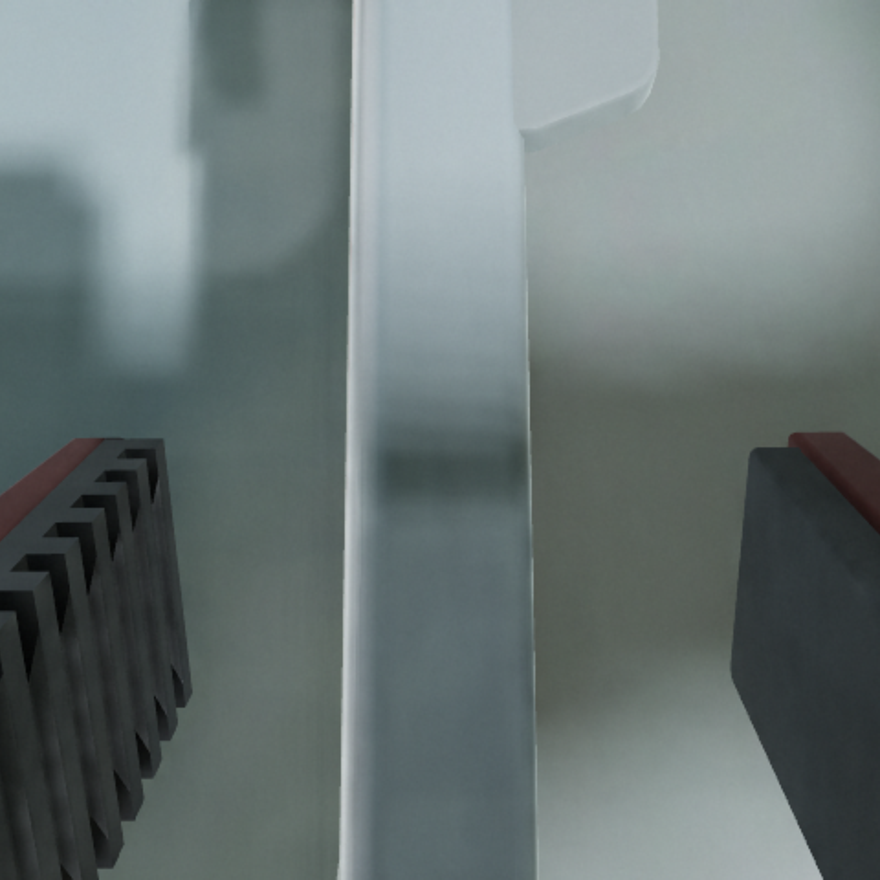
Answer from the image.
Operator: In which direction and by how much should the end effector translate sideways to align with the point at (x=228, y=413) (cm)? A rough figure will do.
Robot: left 3
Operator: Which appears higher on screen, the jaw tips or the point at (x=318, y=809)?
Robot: the jaw tips
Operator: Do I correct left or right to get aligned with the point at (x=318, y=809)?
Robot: left
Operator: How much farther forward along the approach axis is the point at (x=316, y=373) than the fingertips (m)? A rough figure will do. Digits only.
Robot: 0.08
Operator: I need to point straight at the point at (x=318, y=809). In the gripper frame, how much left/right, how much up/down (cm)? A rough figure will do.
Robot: left 2, down 6
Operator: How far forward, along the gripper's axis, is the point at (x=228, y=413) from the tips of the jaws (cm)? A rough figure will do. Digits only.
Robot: 7
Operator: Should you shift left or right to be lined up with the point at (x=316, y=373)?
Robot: left
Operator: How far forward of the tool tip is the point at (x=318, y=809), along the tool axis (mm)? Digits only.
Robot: 46
